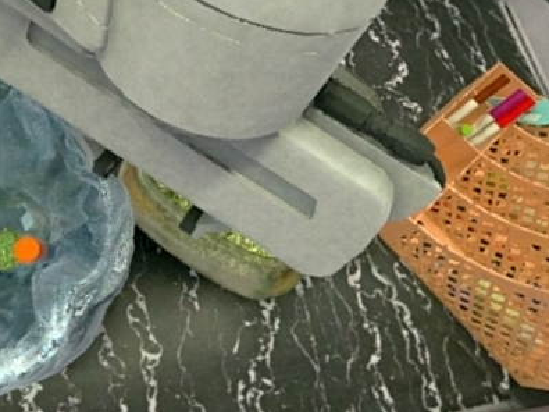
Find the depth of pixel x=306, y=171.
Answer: I'd estimate 161mm.
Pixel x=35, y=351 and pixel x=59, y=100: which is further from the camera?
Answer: That would be pixel x=35, y=351.
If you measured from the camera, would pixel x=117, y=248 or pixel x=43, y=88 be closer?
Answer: Pixel x=43, y=88 is in front.
